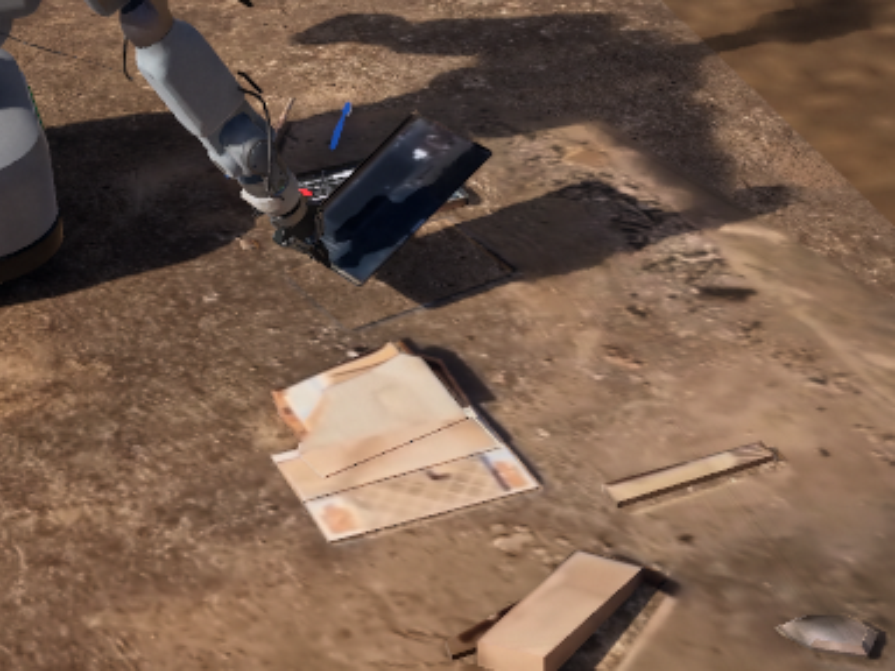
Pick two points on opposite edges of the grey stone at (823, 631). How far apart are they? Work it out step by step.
Real size ≈ 11.8 cm
Edges: (781, 625), (876, 639)
Size in pixels = sqrt((876 - 781)^2 + (639 - 625)^2) = 96 px
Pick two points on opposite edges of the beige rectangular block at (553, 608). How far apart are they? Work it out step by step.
Real size ≈ 9.9 cm
Edges: (533, 588), (585, 640)
Size in pixels = sqrt((585 - 533)^2 + (640 - 588)^2) = 74 px
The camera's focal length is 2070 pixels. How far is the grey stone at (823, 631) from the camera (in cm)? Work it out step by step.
Distance from the camera = focal length * real size / size in pixels = 2070 * 11.8 / 96 = 254.4 cm
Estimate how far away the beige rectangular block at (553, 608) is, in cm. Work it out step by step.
Distance from the camera = focal length * real size / size in pixels = 2070 * 9.9 / 74 = 276.9 cm
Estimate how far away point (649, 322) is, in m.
3.288
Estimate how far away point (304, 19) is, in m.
4.328
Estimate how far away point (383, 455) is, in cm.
301.6
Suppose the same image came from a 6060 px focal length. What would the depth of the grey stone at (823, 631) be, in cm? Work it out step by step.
Distance from the camera = focal length * real size / size in pixels = 6060 * 11.8 / 96 = 744.9 cm
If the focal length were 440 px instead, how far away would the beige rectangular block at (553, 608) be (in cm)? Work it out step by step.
Distance from the camera = focal length * real size / size in pixels = 440 * 9.9 / 74 = 58.9 cm
